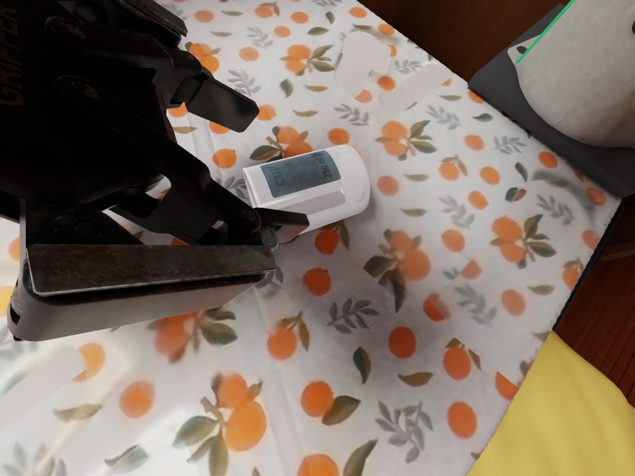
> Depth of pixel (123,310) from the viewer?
0.064 meters
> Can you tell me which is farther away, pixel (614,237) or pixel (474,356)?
pixel (614,237)
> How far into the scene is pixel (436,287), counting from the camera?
0.212 meters
